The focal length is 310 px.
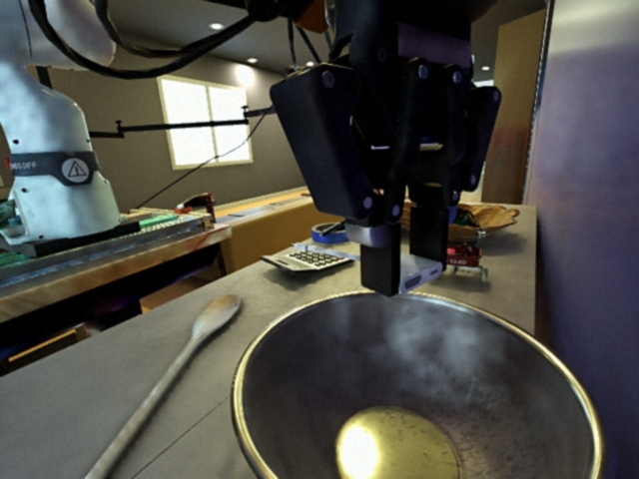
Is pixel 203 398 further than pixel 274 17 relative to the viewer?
Yes

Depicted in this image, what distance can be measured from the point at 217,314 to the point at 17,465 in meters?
0.208

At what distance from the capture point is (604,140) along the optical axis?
273mm

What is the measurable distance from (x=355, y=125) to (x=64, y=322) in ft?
1.961

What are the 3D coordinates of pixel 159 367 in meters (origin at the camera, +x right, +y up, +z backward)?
(-0.162, -0.130, -0.314)

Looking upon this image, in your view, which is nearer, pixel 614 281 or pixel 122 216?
pixel 614 281

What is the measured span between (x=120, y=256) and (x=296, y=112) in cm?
59.8

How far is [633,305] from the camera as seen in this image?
17.1 centimetres

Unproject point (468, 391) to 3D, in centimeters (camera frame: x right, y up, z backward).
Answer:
(11.4, -11.6, -23.6)

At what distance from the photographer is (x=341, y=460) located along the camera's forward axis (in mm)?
210

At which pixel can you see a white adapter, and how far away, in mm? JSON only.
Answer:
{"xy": [415, 270], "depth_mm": 163}

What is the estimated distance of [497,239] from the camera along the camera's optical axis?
0.661m

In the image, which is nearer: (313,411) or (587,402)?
(587,402)

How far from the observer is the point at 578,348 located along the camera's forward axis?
274 mm

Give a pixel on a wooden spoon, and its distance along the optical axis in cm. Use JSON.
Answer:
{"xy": [216, 315], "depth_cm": 39.8}

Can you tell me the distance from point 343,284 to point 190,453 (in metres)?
0.301

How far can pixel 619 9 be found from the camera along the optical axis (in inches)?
10.91

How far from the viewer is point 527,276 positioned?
1.558 ft

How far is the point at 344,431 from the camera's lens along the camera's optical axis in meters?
0.232
